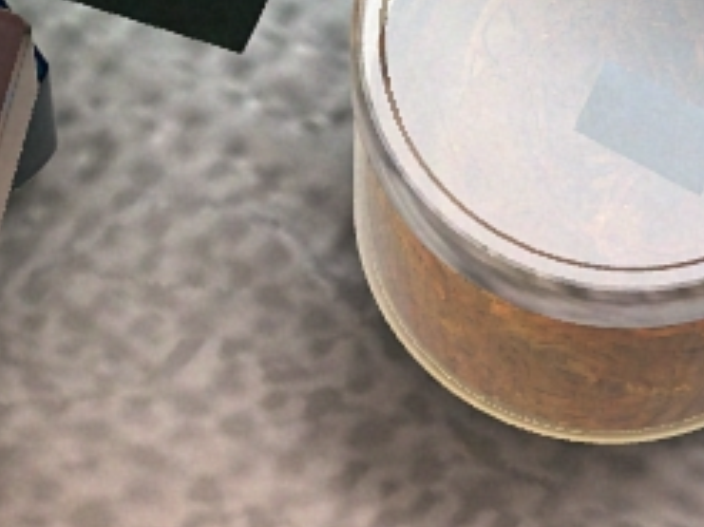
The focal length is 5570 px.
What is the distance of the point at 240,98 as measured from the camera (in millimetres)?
859

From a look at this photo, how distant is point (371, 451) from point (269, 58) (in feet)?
0.22

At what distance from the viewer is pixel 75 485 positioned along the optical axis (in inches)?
32.95

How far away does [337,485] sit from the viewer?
83.7 cm

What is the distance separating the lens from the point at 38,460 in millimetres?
838

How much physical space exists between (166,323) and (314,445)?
0.03 m

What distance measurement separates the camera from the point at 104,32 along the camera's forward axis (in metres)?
0.86

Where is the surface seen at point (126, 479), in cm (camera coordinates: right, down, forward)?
(-3.4, 3.3, 83.7)

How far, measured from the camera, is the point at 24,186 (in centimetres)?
85.4

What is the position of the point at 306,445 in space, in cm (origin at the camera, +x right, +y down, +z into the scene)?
(-0.7, 2.7, 83.9)

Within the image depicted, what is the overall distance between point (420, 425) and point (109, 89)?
0.07m

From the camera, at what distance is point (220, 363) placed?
0.84m

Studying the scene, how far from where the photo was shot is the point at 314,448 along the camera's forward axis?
0.84 m

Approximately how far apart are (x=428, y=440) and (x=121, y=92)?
2.90 inches

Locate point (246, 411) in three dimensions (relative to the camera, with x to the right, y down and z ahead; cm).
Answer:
(-1.6, 2.2, 84.1)

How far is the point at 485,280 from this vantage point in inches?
30.90
